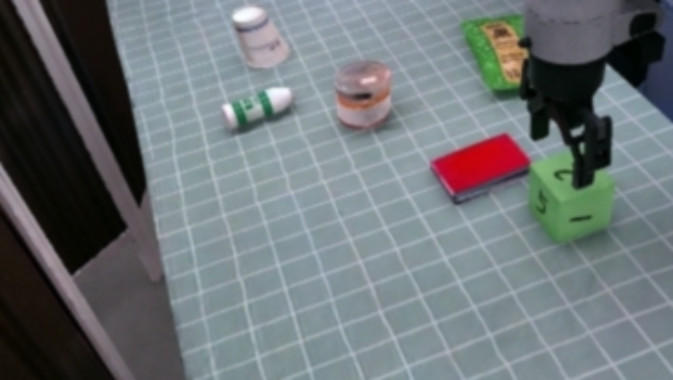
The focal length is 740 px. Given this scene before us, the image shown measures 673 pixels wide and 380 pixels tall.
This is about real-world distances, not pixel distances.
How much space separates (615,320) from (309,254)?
362 millimetres

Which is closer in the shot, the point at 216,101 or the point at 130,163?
the point at 216,101

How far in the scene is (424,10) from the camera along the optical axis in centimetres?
128.1

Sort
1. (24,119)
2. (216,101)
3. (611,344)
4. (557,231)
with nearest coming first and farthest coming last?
(611,344) → (557,231) → (216,101) → (24,119)

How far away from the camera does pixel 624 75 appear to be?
137.3 centimetres

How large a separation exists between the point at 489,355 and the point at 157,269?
4.255ft

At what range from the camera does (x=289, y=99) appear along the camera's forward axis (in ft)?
3.646

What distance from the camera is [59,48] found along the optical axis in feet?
4.870

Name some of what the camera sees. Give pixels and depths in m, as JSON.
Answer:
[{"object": "clear jar", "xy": [362, 112], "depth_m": 1.041}]

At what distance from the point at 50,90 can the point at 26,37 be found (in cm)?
11.8

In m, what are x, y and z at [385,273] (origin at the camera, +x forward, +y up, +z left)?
(0.867, -0.098, -0.058)

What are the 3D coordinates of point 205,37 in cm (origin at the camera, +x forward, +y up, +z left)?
(132.2, 27.1, 23.3)

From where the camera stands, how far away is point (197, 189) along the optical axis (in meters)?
1.028

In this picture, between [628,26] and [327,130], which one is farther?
[327,130]

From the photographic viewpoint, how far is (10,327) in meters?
0.842

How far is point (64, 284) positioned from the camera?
0.916m

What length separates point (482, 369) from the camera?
75.4 centimetres

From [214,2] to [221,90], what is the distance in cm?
29.5
